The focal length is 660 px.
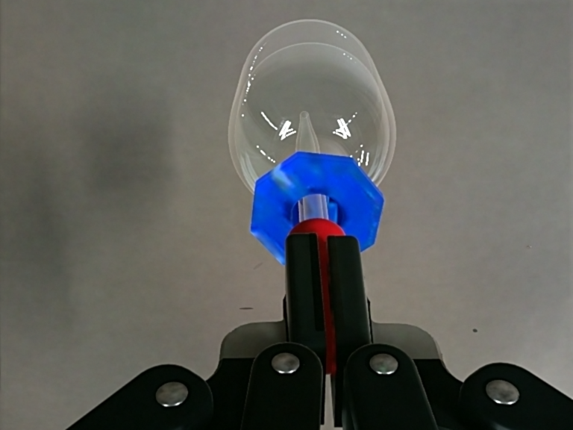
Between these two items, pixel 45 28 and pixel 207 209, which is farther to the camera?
pixel 207 209

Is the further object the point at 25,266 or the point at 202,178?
the point at 25,266

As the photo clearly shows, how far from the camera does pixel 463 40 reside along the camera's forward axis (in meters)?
0.261

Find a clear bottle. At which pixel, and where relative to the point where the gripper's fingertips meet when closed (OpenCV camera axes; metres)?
[298, 117], offset (-0.005, -0.042, 0.047)

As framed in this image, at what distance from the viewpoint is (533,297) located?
1.080ft

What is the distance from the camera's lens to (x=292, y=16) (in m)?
0.256

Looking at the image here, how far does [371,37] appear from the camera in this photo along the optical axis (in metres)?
0.261

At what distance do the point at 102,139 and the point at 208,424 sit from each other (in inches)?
8.04

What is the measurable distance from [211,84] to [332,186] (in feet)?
0.373

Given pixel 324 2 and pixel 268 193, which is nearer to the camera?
pixel 268 193

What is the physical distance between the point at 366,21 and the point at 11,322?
0.233 meters

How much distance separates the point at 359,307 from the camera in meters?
0.125

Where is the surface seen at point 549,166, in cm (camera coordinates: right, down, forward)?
(11.7, -2.2, 29.0)

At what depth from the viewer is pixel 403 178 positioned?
294mm

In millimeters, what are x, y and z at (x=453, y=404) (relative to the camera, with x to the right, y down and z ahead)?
(27, 31, 108)

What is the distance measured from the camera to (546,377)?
0.358 metres

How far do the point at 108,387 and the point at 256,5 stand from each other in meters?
0.226

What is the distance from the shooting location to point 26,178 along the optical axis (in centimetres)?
29.5
